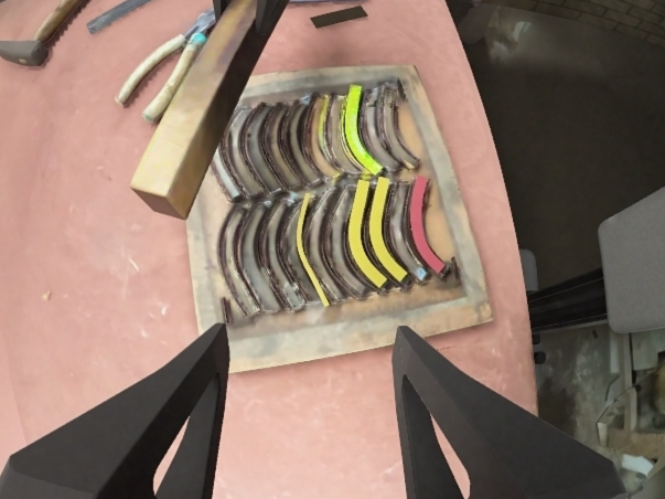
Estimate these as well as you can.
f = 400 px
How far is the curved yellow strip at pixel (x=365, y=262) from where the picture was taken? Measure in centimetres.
29.6
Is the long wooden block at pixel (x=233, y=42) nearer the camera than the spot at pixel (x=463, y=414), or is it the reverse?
spot at pixel (x=463, y=414)
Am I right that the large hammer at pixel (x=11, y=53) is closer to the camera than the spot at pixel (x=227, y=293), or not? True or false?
False.
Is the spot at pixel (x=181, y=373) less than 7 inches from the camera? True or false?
True.
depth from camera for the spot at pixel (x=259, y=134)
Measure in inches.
13.0
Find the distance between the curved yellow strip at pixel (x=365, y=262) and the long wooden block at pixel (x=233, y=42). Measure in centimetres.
17.9
